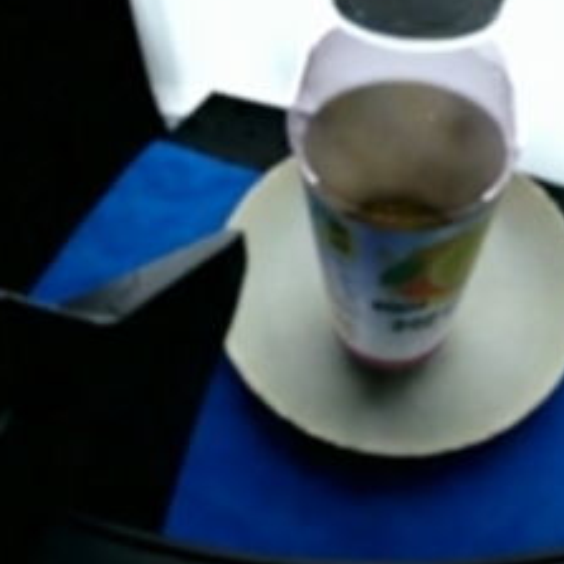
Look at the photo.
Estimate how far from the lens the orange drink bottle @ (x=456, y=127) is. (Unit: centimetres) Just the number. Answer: 8.7
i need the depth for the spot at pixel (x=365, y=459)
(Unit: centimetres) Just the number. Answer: 21.2
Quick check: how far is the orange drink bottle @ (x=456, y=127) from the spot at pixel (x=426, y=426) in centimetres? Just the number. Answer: 16.1
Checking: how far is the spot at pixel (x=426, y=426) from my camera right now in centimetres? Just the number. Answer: 20.6
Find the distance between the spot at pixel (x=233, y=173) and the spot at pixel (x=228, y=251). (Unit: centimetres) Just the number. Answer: 23.0
